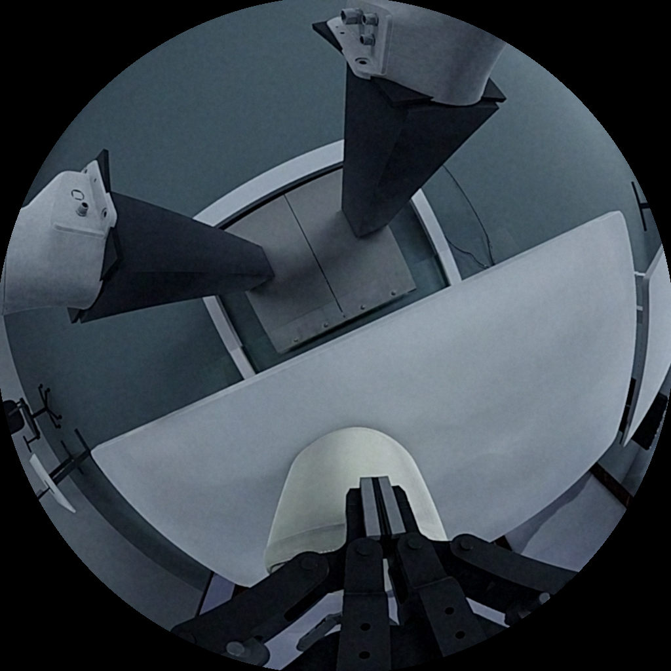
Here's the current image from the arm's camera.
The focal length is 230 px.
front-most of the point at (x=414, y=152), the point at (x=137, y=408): point at (x=414, y=152)
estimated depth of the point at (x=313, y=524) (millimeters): 109
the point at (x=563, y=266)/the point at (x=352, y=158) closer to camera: point at (x=563, y=266)
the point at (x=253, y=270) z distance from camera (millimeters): 680
